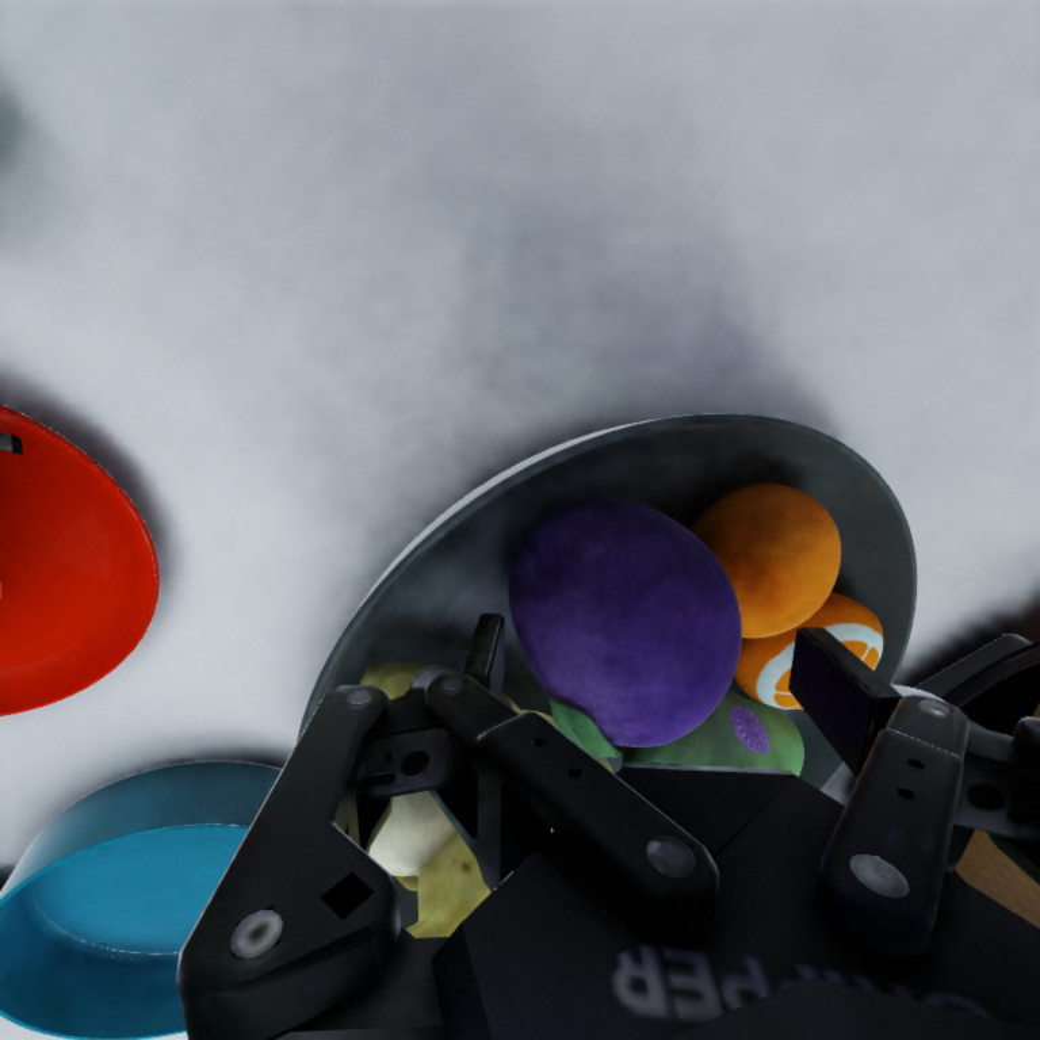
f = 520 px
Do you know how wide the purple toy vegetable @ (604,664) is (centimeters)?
Somewhere near 6.4 cm.
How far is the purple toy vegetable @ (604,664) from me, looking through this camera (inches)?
Somewhere near 5.6 in.
